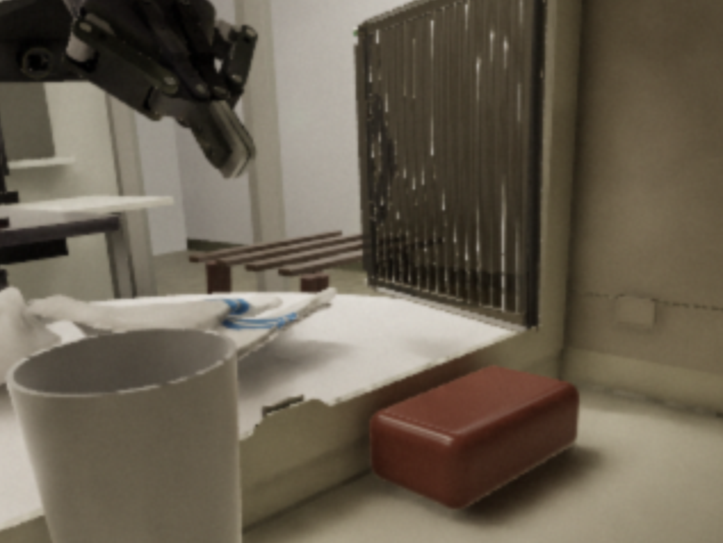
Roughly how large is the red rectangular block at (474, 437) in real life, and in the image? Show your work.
Real size ≈ 10.6 cm
Edge pixels: (378, 476), (578, 395)
Size in pixels = √((578 − 378)² + (476 − 395)²) = 216 px
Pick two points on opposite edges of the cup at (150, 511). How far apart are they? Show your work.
Real size ≈ 5.5 cm
Edge pixels: (52, 539), (239, 486)
Size in pixels = √((239 − 52)² + (539 − 486)²) = 194 px
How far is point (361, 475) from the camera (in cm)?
33.4
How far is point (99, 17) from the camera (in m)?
0.358
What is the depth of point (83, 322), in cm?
52.0
